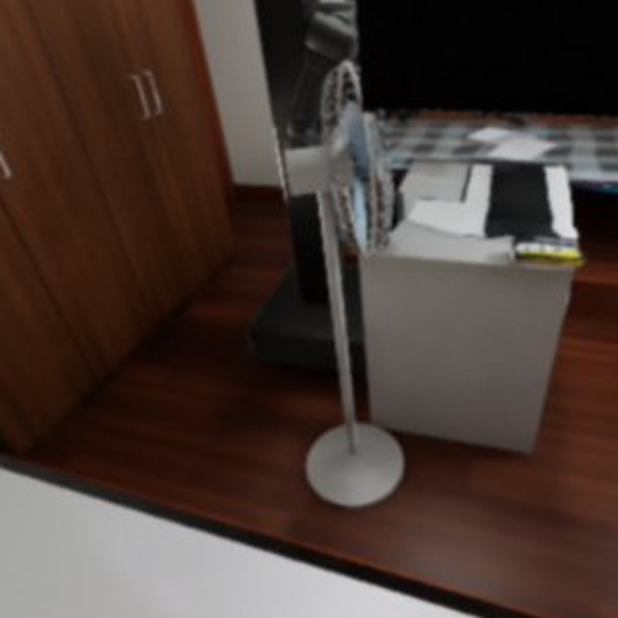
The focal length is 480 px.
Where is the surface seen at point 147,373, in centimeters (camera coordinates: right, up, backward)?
(-69.8, -29.2, -225.1)

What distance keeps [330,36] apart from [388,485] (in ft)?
4.428

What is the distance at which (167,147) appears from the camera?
232.8 cm

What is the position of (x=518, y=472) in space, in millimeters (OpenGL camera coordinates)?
(716, -552, -1561)

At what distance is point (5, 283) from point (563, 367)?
2.097 meters

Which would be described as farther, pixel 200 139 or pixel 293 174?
pixel 200 139

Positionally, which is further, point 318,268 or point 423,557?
point 318,268

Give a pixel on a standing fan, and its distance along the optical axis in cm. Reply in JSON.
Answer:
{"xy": [353, 470], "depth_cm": 161.6}

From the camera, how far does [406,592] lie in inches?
51.28

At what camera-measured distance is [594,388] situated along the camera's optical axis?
180.1cm

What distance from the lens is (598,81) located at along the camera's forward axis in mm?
478

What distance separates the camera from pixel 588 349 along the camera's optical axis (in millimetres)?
1979

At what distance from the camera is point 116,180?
208.3cm

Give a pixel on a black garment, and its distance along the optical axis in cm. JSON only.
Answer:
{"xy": [511, 196], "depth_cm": 158.3}

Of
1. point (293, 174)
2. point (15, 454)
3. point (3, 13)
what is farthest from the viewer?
point (15, 454)

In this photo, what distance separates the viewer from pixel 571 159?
6.844 feet

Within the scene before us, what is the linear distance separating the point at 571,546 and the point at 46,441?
1883mm

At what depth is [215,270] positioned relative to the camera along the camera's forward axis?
9.310 feet

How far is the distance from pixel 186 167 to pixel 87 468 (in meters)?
1.430
